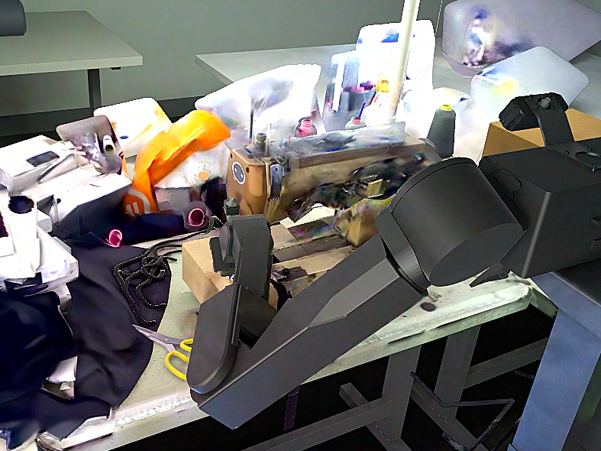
larger camera distance pixel (6, 331) or pixel (260, 391): pixel (6, 331)
nearest pick (pixel (220, 302), pixel (37, 311)): pixel (220, 302)
line length pixel (220, 302) to pixel (37, 311) (centimetres): 43.5
pixel (532, 55) → pixel (380, 148) length (centimetres): 153.5
pixel (532, 55) camera range (centimetres): 259.6
farther object (pixel (380, 148) | pixel (205, 182)): pixel (205, 182)
